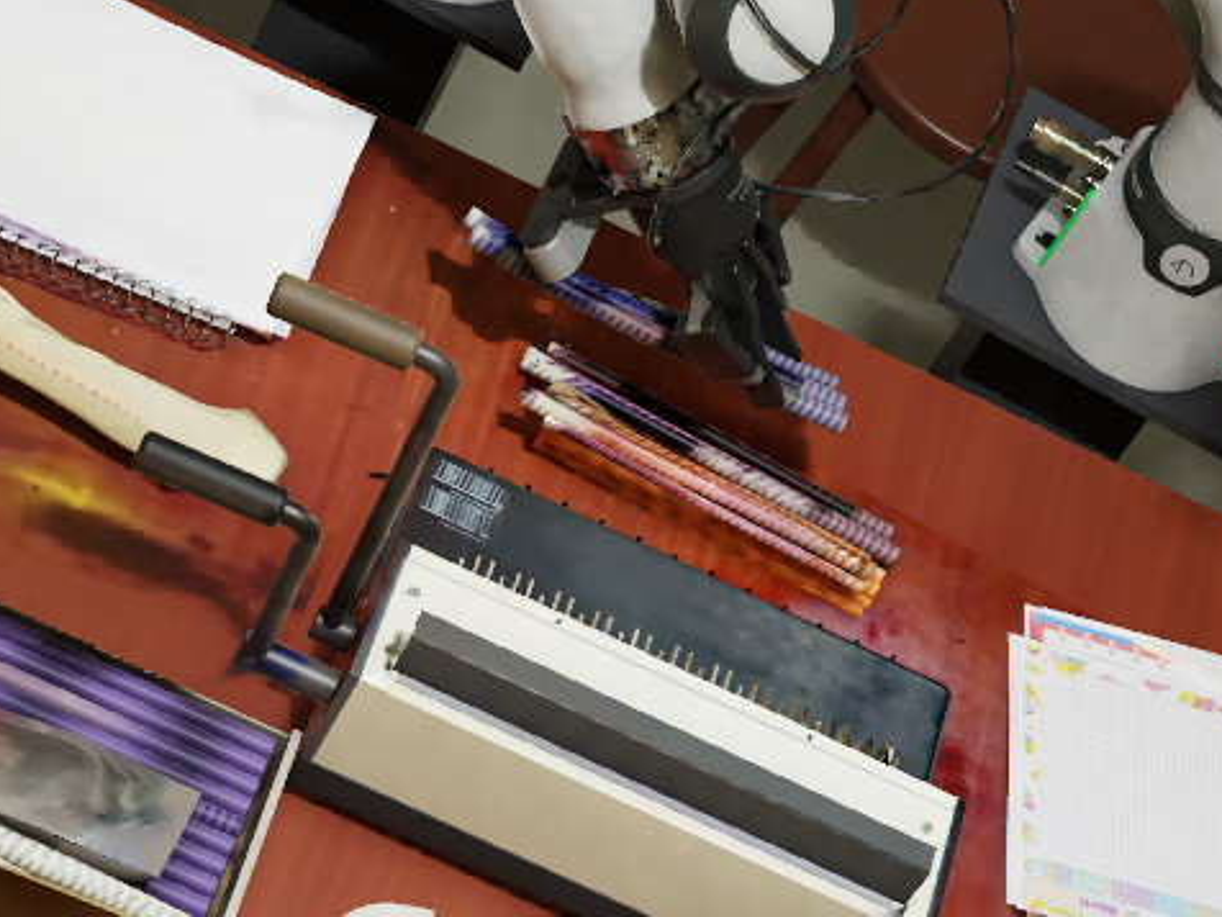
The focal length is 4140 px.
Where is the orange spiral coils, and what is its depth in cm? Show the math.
Position in the image: (571, 427)
Endpoints: (518, 396), (872, 598)
Apparent span = sqrt((872 - 518)**2 + (598 - 396)**2) = 408 px
Physical span ~ 25.6 cm
Distance from the camera = focal length * physical span / apparent span = 4140 * 25.6 / 408 = 259.8 cm
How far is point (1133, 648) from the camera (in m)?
2.678
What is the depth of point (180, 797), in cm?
226.6
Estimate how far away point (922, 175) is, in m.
3.977
